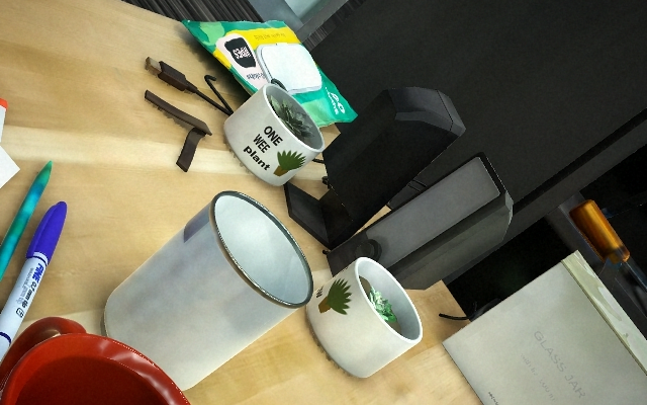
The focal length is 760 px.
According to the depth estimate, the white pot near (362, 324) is 56.7 centimetres from the camera.
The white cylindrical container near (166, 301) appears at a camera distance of 38.0 centimetres.
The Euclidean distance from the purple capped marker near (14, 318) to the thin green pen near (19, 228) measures 6.3 centimetres.
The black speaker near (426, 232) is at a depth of 64.2 centimetres.
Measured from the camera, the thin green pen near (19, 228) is 40.0 centimetres away.
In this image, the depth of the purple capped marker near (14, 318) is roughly 35.5 centimetres.
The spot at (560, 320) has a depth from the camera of 73.2 centimetres.
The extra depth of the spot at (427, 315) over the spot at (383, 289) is 16.6 centimetres.
